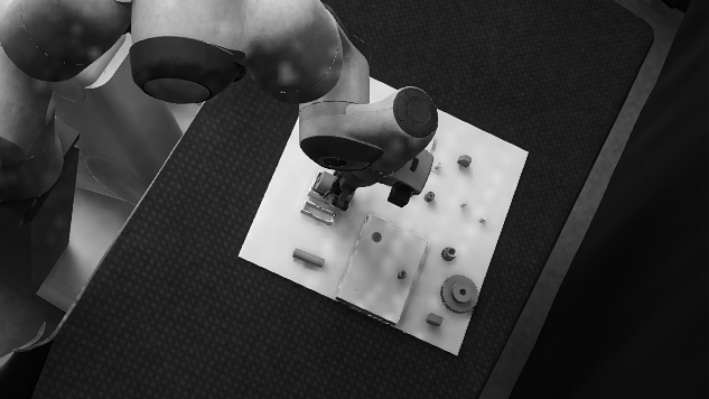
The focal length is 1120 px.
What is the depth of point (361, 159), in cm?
148.0
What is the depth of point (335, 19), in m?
1.386
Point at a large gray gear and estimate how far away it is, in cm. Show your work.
Pixel: (456, 287)
Edge pixels: (448, 278), (469, 310)
Size in the image = sqrt((469 - 448)^2 + (310 - 278)^2) = 38 px
Physical size ≈ 6.2 cm
Depth = focal length * physical size / size in the image = 1120 * 6.2 / 38 = 182.7 cm
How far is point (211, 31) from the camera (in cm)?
111.6
